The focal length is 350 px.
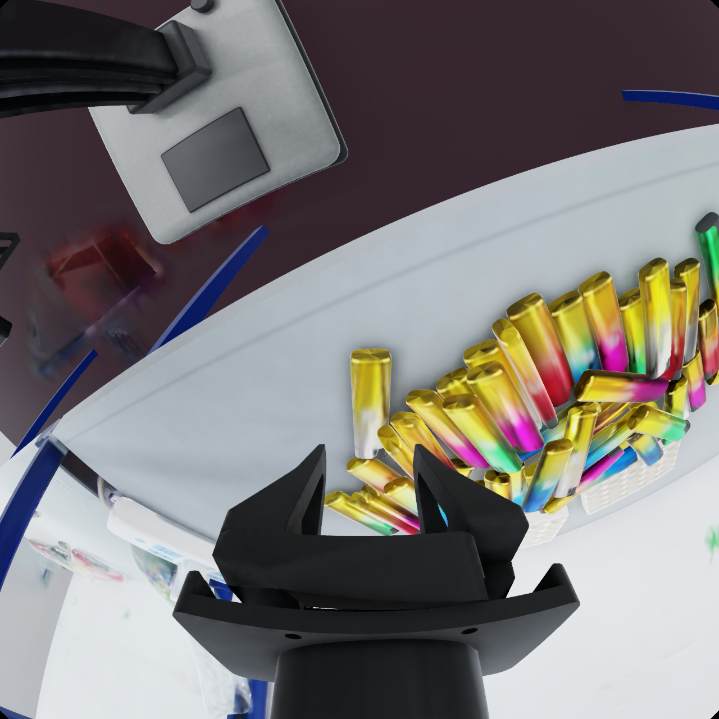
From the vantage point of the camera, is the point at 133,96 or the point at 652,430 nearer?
the point at 652,430

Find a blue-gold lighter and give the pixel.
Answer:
(558,459)

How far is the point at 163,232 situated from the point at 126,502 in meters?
0.597

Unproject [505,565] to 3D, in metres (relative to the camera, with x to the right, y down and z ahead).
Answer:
(0.047, 0.066, 0.090)

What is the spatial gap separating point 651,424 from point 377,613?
8.96 inches

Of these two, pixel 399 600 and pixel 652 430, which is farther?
pixel 652 430

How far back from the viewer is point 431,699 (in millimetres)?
46

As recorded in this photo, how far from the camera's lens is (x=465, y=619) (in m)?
0.059

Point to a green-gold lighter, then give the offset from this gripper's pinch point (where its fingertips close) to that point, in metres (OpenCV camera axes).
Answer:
[486, 427], offset (0.064, -0.009, 0.013)

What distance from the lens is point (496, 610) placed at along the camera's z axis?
60 millimetres

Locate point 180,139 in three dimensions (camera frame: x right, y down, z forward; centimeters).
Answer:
(-35.8, -44.1, 53.1)

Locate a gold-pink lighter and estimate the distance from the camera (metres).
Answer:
(603,321), 0.153 metres

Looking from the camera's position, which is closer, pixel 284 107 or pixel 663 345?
pixel 663 345

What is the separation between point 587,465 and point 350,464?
0.180 m

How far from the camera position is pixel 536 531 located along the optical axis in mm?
307

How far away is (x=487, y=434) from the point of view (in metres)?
0.181

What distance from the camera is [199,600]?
0.202 ft

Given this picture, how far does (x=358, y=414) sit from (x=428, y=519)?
0.243ft

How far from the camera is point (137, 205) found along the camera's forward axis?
0.610 m

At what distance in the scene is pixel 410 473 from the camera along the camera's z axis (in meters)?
0.200

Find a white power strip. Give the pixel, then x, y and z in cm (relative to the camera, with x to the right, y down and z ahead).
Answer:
(157, 536), at (-21.6, 18.9, 29.4)

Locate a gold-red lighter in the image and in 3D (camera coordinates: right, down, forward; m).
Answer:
(540, 399), at (0.099, 0.022, 0.172)

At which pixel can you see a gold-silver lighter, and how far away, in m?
(365, 413), 0.192 m
